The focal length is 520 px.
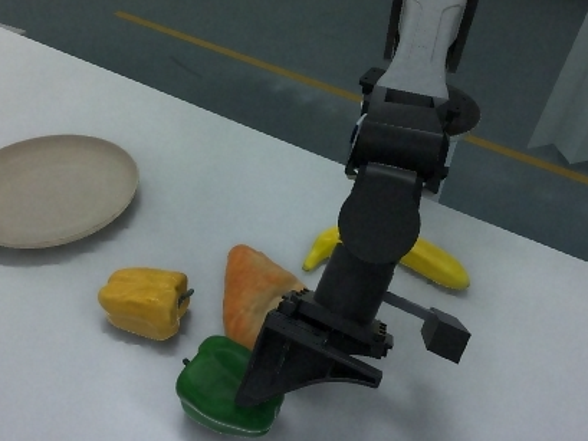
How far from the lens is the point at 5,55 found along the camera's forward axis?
98.2 cm

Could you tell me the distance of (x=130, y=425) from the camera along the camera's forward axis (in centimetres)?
47.3

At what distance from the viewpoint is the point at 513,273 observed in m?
0.642

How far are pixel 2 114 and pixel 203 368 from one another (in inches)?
24.56

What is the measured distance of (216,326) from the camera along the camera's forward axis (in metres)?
0.559

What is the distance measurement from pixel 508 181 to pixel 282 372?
6.396 feet

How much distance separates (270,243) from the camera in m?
0.656

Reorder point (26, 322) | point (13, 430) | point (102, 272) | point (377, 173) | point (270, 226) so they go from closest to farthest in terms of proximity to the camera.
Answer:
point (377, 173), point (13, 430), point (26, 322), point (102, 272), point (270, 226)

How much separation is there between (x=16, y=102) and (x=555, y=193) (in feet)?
6.408

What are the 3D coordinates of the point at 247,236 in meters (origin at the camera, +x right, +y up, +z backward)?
(-0.059, -0.020, -0.663)

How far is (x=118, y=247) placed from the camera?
63.6 cm

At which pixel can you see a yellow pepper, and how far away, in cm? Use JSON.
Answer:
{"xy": [134, 298], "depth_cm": 51.6}

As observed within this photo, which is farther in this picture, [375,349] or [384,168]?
[375,349]

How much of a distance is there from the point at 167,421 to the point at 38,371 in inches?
5.61

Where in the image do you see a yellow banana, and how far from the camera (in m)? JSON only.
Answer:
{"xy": [446, 270], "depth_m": 0.602}

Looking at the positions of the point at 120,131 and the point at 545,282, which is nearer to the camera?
the point at 545,282

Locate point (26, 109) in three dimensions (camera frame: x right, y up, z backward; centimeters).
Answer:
(-43.6, 18.0, -84.9)

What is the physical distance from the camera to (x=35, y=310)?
1.838ft

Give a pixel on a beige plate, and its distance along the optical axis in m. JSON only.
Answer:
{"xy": [36, 193], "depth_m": 0.692}

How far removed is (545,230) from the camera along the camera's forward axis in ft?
6.300
